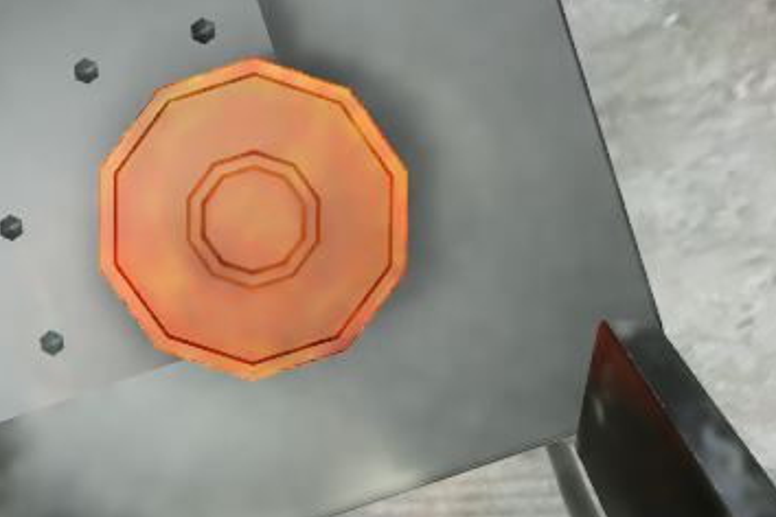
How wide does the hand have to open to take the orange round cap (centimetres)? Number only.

6.1

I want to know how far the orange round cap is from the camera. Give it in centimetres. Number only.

18.3

